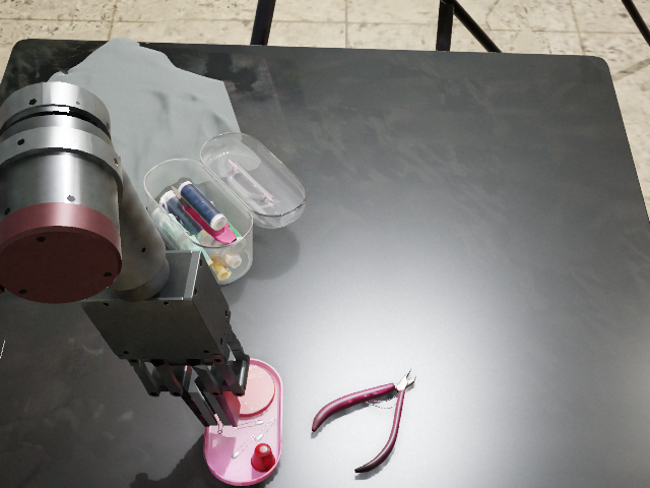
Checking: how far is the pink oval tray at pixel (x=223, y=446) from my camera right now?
907 mm
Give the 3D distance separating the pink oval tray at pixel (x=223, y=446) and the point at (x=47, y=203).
418 mm
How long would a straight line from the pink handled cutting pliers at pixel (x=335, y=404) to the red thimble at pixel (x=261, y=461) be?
86 mm
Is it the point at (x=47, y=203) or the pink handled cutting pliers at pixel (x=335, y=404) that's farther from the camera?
the pink handled cutting pliers at pixel (x=335, y=404)
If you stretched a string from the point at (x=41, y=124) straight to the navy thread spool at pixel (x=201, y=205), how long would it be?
453 mm
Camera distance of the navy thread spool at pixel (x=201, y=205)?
1023 mm
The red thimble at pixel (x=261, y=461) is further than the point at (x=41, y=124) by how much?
310 mm
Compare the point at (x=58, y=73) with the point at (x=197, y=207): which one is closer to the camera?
the point at (x=197, y=207)
